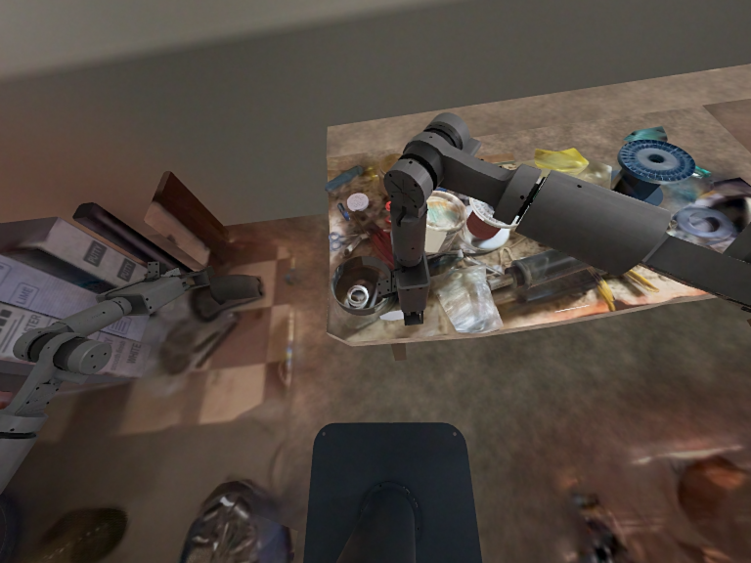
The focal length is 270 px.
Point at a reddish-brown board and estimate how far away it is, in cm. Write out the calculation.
Location: (175, 199)
Opposite edges: (154, 194), (224, 247)
Size in the image = sqrt((224 - 154)**2 + (247 - 194)**2) = 88 px
True size ~ 48.2 cm
Depth = focal length * true size / size in the image = 270 * 48.2 / 88 = 147.9 cm
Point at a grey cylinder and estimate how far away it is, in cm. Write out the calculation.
Location: (548, 260)
Opposite edges: (532, 255), (542, 283)
Size in the image = sqrt((542 - 532)**2 + (283 - 255)**2) = 30 px
True size ~ 5.9 cm
Depth = focal length * true size / size in the image = 270 * 5.9 / 30 = 53.1 cm
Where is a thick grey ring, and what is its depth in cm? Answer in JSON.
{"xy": [697, 237], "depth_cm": 56.3}
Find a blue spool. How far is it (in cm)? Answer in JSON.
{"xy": [642, 176], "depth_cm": 55.1}
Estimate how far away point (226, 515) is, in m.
1.064
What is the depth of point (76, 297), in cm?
124.0
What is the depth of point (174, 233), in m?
1.358
